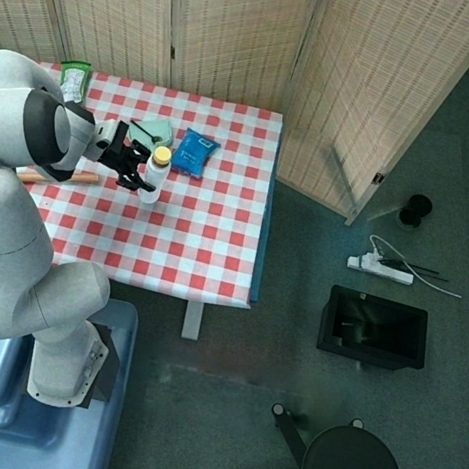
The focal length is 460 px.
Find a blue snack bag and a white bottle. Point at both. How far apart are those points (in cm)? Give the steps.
Blue snack bag: pixel (186, 158), depth ≈ 139.2 cm
White bottle: pixel (158, 173), depth ≈ 117.4 cm
Offset across the image ≈ 11.2 cm
Depth offset = 139.2 - 117.4 = 21.8 cm
Straight-line distance = √(offset across the image² + depth offset²) = √(11.2² + 21.8²) = 24.5 cm
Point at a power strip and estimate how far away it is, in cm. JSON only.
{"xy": [376, 269], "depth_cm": 214.5}
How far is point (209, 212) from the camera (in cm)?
137.2
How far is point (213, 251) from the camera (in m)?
1.32
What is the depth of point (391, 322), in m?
2.01
